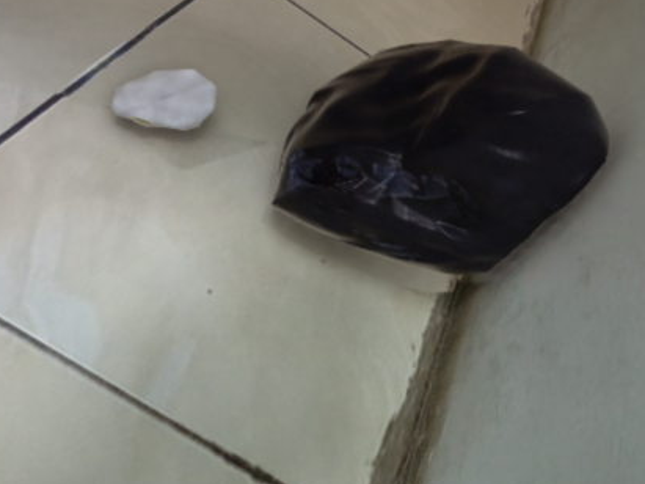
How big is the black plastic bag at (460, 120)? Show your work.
Physical size ≈ 15.9 cm
Edges: (391, 259), (498, 45)
Size in the image = √((498 − 391)² + (259 − 45)²) = 239 px
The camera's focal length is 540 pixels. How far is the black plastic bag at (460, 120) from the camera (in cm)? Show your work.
Distance = focal length × physical size ÷ size in the image = 540 × 15.9 ÷ 239 = 35.9 cm
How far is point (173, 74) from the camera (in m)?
0.404
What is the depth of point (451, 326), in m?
0.412
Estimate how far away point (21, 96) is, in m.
0.369
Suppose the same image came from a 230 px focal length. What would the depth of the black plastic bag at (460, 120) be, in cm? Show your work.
Distance = focal length × physical size ÷ size in the image = 230 × 15.9 ÷ 239 = 15.3 cm
